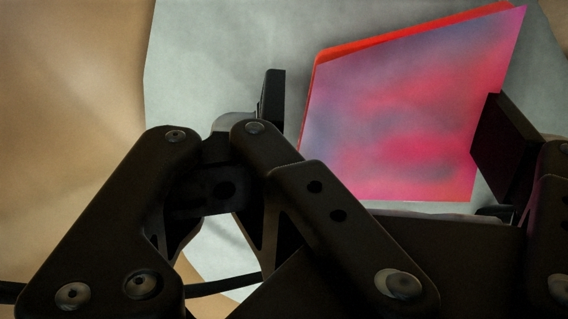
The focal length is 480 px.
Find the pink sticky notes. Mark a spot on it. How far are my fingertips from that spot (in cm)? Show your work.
Where the fingertips would meet: pixel (376, 95), depth ≈ 16.7 cm
Pink sticky notes: pixel (410, 132), depth ≈ 16.1 cm
Forward = object depth − fingertip depth = 16.1 − 16.7 = -0.6 cm
Right of the fingertips ≈ 1.0 cm
Down from the fingertips ≈ 1.3 cm
Distance = √(forward² + right² + down²) = √((-0.6)² + 1.0² + 1.3²) = 1.7 cm
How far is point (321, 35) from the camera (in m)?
0.166
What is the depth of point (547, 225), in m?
0.087
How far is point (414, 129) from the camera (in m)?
0.160
